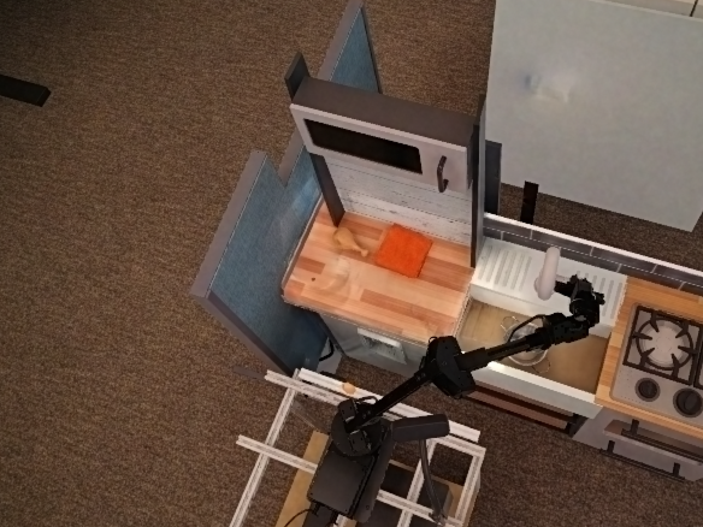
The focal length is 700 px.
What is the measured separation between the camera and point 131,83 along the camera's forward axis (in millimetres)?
2622

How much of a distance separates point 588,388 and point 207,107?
166.2 centimetres

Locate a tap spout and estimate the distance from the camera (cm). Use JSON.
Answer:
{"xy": [549, 273], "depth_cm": 129.9}

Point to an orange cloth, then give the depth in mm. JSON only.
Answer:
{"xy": [411, 260], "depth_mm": 1585}

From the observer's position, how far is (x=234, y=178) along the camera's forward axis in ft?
7.839

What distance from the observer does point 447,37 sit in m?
2.471

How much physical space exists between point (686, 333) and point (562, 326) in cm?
35.5

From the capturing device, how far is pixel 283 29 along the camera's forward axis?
8.552ft

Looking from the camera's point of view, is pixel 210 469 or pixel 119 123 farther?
pixel 119 123

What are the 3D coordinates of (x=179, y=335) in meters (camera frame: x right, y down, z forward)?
(-0.526, 0.219, 2.203)

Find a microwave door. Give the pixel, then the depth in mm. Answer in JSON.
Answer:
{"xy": [317, 136], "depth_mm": 1281}

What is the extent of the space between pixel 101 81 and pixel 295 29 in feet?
2.460

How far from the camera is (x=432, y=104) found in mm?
2375

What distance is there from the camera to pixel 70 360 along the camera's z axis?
223.2cm

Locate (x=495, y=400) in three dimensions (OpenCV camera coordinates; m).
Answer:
(0.382, 0.362, 1.865)

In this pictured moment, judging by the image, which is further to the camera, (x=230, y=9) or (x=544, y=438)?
(x=230, y=9)

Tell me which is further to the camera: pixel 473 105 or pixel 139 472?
pixel 473 105

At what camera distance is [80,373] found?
7.248 feet

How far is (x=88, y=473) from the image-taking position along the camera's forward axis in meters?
2.085

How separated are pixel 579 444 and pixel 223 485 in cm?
98.7
